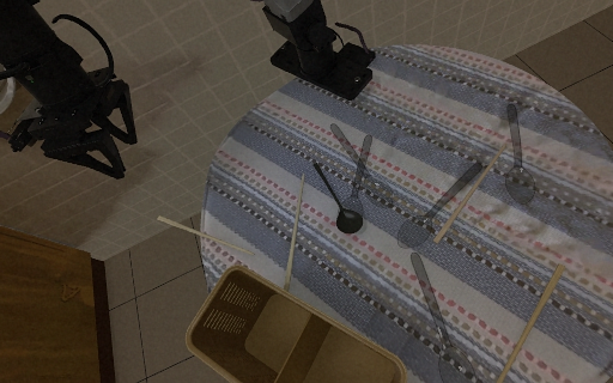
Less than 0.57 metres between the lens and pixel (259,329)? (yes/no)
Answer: yes
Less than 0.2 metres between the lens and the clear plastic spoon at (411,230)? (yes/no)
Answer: no
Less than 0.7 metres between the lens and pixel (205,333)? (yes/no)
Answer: yes
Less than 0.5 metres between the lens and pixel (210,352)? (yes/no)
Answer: yes
